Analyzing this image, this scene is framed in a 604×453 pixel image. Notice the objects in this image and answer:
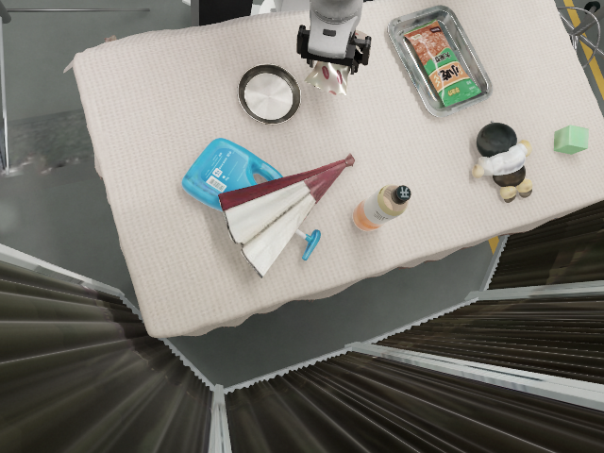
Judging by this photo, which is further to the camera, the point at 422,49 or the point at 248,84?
the point at 422,49

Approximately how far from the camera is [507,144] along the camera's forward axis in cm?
104.7

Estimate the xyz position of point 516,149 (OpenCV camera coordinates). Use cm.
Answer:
(48.4, -17.4, 106.0)

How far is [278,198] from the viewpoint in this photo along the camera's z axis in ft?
3.075

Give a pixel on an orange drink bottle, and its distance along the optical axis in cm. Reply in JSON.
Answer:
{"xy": [374, 207], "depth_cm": 88.9}

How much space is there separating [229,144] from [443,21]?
25.37 inches

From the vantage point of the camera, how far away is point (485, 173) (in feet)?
3.529

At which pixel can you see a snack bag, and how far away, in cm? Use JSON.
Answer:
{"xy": [420, 37], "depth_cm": 111.6}

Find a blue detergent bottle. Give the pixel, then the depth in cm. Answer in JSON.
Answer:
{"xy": [235, 174], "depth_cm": 92.2}

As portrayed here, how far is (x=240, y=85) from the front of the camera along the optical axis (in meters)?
1.014

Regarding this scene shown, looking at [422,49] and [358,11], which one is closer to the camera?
[358,11]

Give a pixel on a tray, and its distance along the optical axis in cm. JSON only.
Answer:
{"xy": [426, 85], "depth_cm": 112.1}

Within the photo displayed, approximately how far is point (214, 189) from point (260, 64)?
317mm

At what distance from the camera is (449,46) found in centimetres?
113.3

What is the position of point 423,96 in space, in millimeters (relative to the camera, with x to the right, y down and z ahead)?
(281, -302, 1092)

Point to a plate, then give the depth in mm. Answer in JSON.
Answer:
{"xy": [265, 104], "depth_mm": 1030}

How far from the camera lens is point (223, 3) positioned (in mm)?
1210

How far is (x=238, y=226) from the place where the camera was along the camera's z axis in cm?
88.6

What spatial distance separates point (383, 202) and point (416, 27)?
52.9 centimetres

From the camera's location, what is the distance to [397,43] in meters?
1.105

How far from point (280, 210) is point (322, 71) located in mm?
291

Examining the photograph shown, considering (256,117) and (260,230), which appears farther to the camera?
(256,117)
